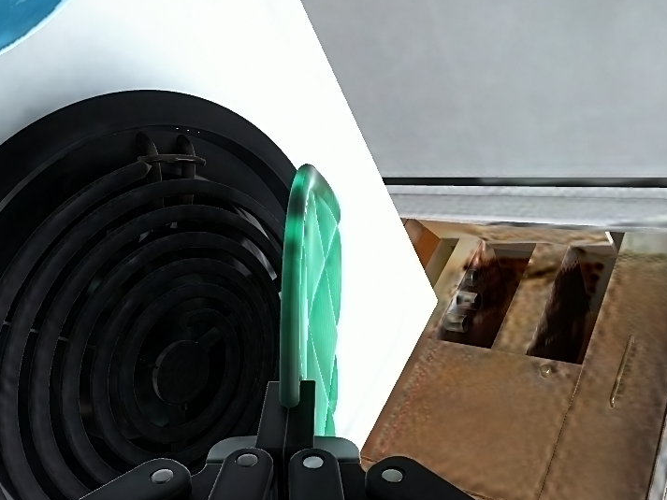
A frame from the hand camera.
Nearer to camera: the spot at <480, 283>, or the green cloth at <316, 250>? The green cloth at <316, 250>
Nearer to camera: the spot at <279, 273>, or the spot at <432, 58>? The spot at <279, 273>
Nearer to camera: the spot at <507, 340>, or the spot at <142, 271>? The spot at <142, 271>
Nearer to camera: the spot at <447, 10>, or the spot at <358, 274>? The spot at <358, 274>
